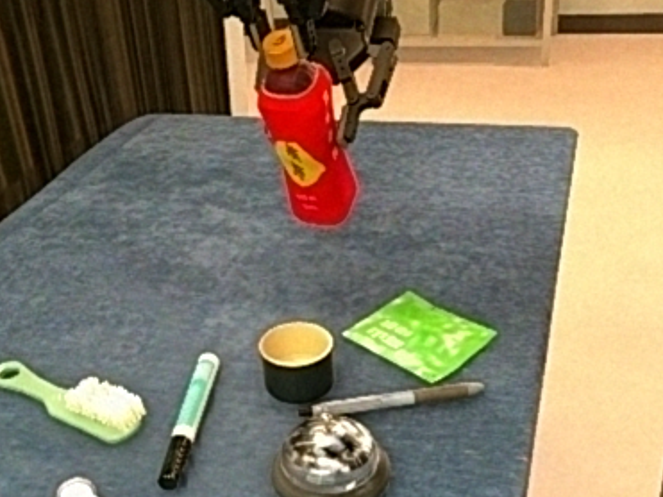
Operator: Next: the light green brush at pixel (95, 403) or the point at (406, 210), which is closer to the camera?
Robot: The light green brush at pixel (95, 403).
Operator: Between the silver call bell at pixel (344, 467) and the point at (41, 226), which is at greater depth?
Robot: the point at (41, 226)
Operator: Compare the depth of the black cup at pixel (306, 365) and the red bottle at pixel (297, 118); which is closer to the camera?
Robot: Closer: the black cup
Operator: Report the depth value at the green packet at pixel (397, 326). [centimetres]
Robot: It's about 75.8 centimeters away.
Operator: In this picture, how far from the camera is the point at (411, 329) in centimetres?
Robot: Estimated at 75.1 centimeters.
